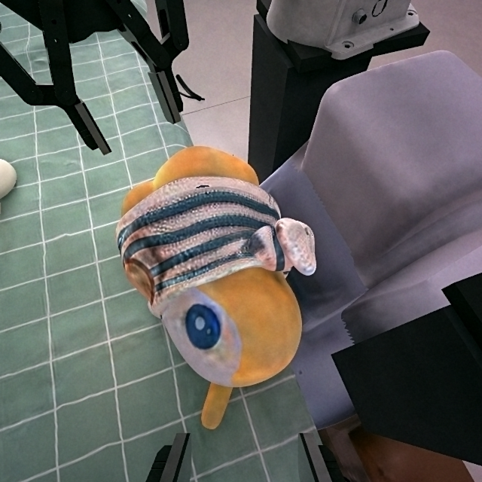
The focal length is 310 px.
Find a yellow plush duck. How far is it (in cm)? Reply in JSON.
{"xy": [212, 244], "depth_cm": 18.7}
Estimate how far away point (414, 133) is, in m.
0.33
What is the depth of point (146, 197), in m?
0.20
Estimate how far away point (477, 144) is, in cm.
32.7
